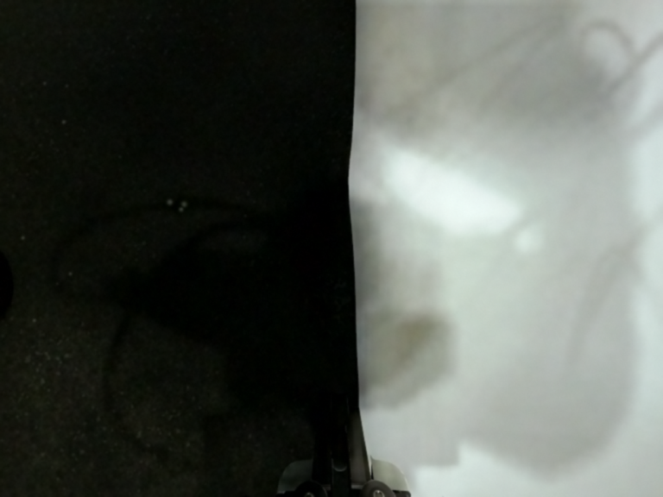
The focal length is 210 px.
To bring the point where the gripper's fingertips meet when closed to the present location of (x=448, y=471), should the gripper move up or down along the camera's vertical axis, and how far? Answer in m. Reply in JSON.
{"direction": "down", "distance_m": 0.028}

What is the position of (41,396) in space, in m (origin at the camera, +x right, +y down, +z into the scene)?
(-0.150, 0.077, 0.109)

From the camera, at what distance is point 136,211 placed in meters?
0.113

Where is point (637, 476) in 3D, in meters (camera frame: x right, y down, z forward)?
(0.164, 0.123, 0.113)

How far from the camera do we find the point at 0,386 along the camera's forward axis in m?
0.109

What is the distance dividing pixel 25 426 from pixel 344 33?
260 mm

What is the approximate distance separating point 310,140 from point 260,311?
91 mm

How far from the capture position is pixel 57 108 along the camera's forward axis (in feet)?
0.377

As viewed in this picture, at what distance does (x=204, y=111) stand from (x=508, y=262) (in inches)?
7.37

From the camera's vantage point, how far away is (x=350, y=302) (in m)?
0.103

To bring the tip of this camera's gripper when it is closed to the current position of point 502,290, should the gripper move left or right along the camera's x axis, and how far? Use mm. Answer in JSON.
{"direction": "right", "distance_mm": 91}

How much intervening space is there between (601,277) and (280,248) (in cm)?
17.7

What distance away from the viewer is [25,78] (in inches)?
4.54

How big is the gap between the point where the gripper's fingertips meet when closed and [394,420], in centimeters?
3.0

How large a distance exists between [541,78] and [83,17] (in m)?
0.260

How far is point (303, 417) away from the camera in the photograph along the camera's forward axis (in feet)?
0.358

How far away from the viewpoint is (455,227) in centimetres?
11.7

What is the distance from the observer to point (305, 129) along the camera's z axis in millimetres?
105

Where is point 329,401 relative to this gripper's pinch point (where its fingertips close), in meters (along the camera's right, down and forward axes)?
(-0.005, -0.012, 0.000)

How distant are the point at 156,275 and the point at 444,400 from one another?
16.8 centimetres

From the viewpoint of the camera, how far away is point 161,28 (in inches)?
4.61

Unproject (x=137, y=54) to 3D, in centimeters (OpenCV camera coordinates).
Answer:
(-10.7, -10.7, 11.6)
